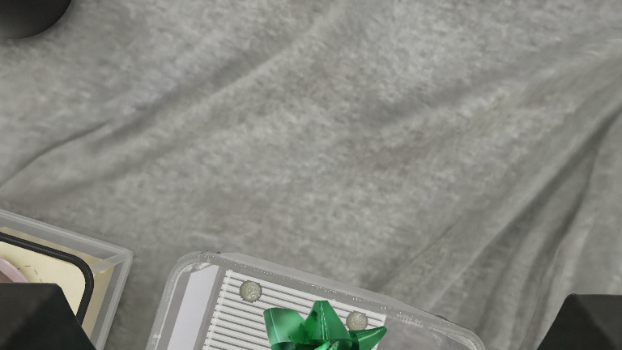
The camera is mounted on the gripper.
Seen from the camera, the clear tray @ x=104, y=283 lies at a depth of 17.3cm.
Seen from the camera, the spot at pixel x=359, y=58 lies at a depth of 20.9cm.
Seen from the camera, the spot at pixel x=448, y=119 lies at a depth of 20.6cm.
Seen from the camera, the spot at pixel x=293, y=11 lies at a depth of 21.5cm.
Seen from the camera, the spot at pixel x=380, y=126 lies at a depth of 20.5cm.
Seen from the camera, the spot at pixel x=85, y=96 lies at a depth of 21.1cm.
